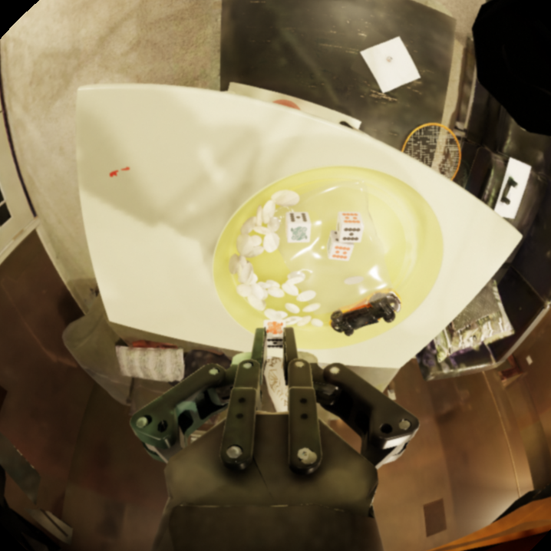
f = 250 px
Now find how far the point at (x=113, y=334) is from the clear plastic wrapper located at (x=331, y=247). Use mm.

1899mm

How far is the point at (x=113, y=334) from where the picture was taken (mm)?

1557mm

Determine whether the point at (x=449, y=111) is positioned at a distance of less than 500mm from the camera. (Y/N)

N

How far away from the viewer does the clear plastic wrapper located at (x=331, y=247) sit (mm)?

172mm

Along the viewing direction, how far away is the white paper napkin located at (x=379, y=54) (mm)?

556mm

How much distance lies between the point at (x=484, y=328) and the white paper napkin located at (x=379, y=54), point to point (mm)?

1494mm

